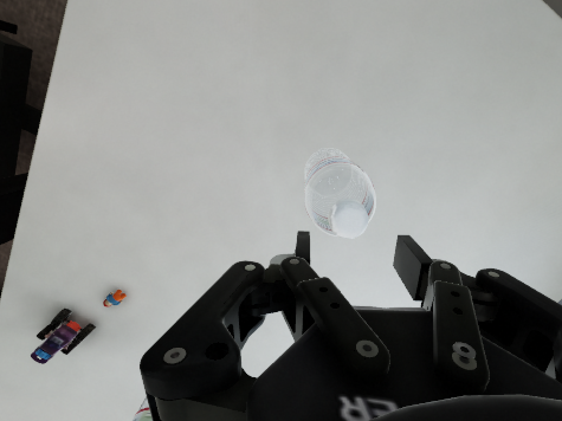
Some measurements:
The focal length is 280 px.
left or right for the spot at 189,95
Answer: left
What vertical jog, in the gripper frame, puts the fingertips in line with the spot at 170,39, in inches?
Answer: 6.1 in up
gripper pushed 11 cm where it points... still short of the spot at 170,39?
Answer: yes
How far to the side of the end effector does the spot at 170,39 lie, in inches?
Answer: 7.1 in to the left
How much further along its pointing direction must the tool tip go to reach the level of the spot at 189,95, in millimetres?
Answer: approx. 222 mm
